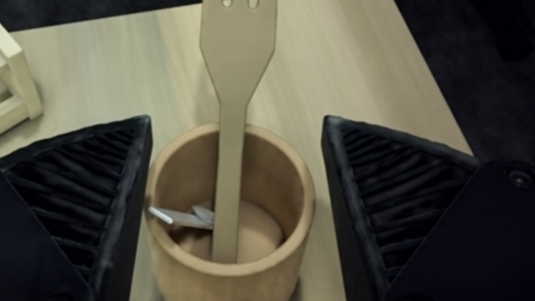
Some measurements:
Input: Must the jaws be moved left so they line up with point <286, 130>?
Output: no
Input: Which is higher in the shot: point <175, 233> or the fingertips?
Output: the fingertips
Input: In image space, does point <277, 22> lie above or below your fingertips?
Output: above
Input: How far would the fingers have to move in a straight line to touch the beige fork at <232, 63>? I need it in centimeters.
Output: approximately 3.7 cm
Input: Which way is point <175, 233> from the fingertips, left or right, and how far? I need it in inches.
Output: left 1.0 in
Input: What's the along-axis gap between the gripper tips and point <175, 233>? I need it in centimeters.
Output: approximately 2.9 cm
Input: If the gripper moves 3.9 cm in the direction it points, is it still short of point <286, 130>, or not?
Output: yes
